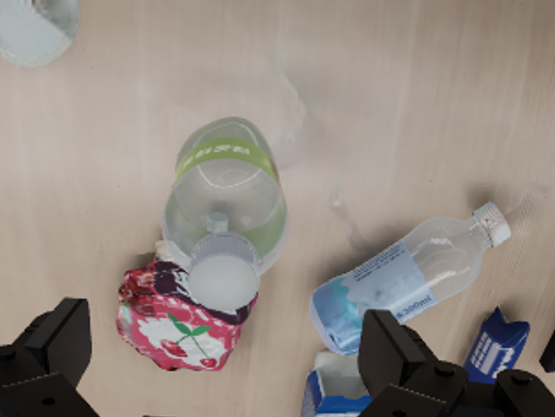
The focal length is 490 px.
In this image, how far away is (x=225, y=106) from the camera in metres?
0.326

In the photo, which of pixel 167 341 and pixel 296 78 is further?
pixel 167 341

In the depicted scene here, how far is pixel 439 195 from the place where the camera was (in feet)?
1.207

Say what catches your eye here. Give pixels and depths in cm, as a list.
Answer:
- clear bottle (250, 204): 22.3 cm

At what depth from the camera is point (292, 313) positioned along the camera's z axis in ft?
1.335

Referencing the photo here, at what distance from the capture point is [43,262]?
14.45 inches

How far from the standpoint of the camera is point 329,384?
0.448m

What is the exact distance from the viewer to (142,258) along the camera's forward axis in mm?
373

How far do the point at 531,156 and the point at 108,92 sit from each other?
0.325 m

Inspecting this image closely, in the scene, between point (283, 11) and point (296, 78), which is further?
point (296, 78)

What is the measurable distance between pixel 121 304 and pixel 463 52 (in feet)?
1.057

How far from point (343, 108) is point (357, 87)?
0.018 metres

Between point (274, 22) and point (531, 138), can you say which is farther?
point (531, 138)

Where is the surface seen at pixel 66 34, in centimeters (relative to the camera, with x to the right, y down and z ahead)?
(-13.8, -11.7, 28.9)

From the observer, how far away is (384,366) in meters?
0.124

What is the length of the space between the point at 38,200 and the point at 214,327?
0.555 feet

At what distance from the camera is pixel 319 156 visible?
0.347m

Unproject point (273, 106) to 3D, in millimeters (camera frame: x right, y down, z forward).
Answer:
(-3, -69, 328)
